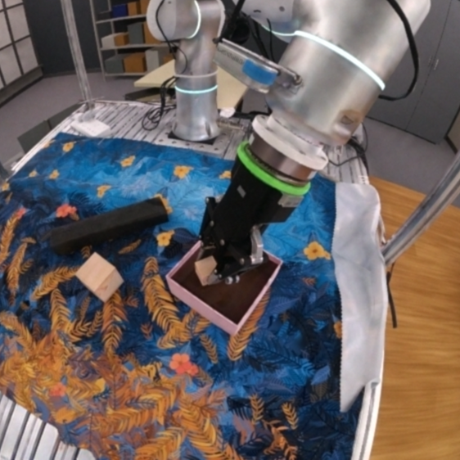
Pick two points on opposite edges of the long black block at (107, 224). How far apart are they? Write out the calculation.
True size ≈ 6.3 cm
Edges: (103, 212), (112, 239)
Size in pixels = √((112 − 103)² + (239 − 212)²) = 28 px
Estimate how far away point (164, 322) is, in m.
0.432
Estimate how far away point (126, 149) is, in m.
0.762
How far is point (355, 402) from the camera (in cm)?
33.1
